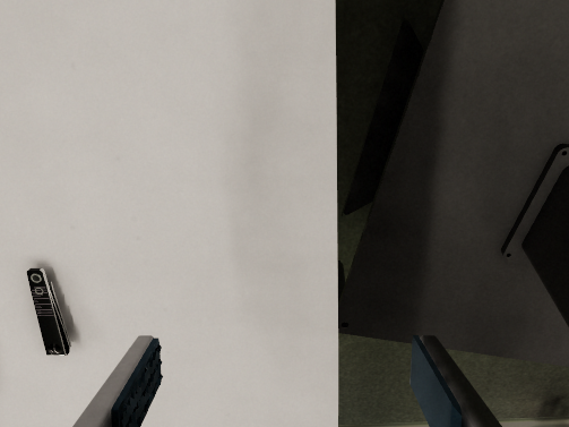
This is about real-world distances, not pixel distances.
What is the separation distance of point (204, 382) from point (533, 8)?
0.532 m

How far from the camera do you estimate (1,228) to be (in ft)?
0.888

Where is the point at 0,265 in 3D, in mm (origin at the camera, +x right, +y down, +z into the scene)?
(-146, 27, 283)

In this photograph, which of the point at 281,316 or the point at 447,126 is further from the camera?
the point at 447,126

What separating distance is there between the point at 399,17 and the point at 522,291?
463mm

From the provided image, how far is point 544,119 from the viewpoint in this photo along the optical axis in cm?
67.8

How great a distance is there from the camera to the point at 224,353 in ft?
1.038

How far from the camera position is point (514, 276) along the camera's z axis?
2.646 feet

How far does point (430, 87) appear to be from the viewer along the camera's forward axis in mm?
658

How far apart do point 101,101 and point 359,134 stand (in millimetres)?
794

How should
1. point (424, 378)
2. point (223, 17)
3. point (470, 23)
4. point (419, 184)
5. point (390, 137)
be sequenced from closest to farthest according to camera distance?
point (424, 378), point (223, 17), point (470, 23), point (419, 184), point (390, 137)

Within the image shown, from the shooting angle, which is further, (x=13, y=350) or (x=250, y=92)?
(x=13, y=350)

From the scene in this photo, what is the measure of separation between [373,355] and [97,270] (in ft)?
3.613

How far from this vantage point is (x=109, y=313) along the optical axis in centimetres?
30.0

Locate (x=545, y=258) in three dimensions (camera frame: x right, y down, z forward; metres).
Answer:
(0.331, 0.058, 0.697)

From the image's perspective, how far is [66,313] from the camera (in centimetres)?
30.0

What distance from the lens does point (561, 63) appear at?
64.3 cm

